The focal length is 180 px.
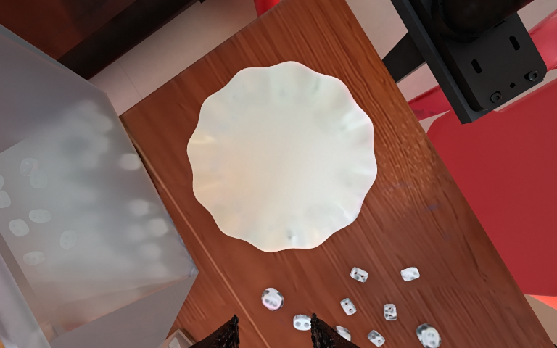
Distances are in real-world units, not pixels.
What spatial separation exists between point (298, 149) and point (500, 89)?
0.209 meters

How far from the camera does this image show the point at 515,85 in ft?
0.603

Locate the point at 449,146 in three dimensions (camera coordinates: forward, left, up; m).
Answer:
(0.326, -0.302, 0.048)

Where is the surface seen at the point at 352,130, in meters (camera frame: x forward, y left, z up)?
(0.186, -0.075, 0.044)

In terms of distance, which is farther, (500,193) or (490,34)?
(500,193)

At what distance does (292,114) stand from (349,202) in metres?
0.112

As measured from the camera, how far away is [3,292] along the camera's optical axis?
8.4 centimetres

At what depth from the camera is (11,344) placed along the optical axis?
0.269ft

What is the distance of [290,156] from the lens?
207mm

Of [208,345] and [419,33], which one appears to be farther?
[419,33]

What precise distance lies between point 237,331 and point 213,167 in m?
0.146

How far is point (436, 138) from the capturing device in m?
0.328

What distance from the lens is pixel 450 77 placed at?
7.68 inches

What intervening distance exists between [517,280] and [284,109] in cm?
52.2

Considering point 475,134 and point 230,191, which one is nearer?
point 230,191

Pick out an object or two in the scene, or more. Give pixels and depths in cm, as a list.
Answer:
- white wavy plate (291, 191): 21.0 cm
- white rounded disc (271, 299): 21.9 cm

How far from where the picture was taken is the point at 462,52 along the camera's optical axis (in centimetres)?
18.4

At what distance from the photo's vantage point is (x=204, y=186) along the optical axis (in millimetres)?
196
